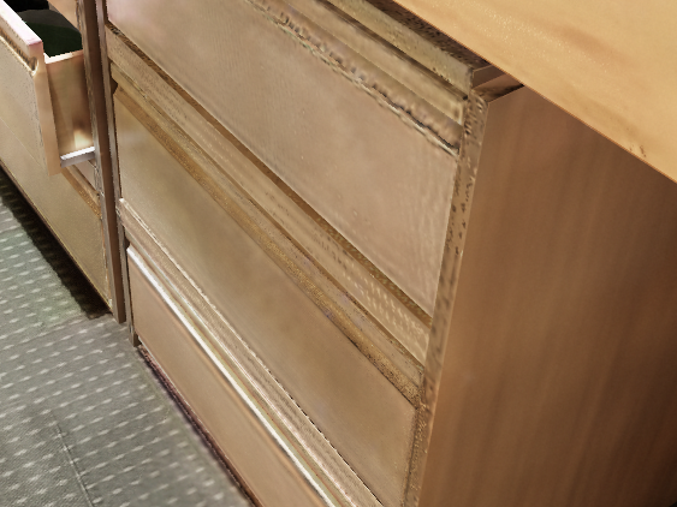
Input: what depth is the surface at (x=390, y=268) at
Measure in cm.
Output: I'd say 81.3 centimetres.
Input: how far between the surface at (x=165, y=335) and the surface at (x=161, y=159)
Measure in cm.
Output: Around 30.3 centimetres.
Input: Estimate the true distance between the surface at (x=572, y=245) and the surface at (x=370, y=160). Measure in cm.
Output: 17.6 centimetres or so.
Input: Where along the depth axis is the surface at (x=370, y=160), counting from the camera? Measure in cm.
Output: The surface at (x=370, y=160) sits about 78.1 centimetres away.
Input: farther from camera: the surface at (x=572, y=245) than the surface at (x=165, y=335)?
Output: no
